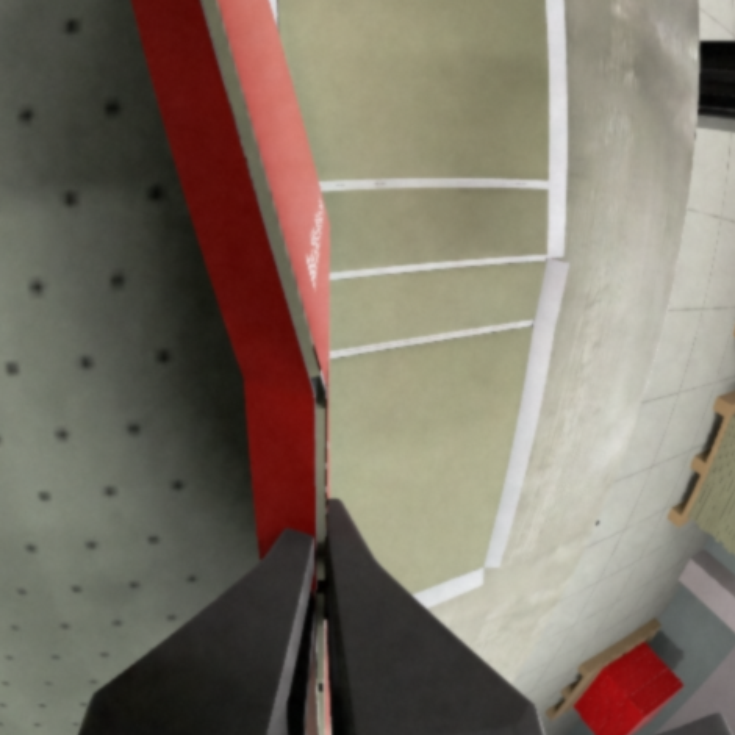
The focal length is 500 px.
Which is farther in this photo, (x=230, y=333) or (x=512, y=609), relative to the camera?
(x=512, y=609)

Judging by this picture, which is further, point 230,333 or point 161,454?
point 161,454

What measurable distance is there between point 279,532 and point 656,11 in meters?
0.416

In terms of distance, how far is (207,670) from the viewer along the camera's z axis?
0.153 feet

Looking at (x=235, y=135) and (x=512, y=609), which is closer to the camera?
(x=235, y=135)

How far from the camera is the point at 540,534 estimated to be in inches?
17.21

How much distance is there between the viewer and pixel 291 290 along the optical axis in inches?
2.72

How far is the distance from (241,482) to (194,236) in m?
0.145

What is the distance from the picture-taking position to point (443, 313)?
28.3 centimetres

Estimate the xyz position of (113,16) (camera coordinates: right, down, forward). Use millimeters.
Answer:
(-107, -154, 159)

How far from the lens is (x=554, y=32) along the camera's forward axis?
238 millimetres

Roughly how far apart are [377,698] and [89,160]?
224 millimetres

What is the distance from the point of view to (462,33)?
0.220 metres

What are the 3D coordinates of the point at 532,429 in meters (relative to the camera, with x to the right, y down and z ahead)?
(0.120, 0.045, 0.348)

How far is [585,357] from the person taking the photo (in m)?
0.359

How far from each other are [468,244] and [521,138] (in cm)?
7.2

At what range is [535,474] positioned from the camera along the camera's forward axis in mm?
392
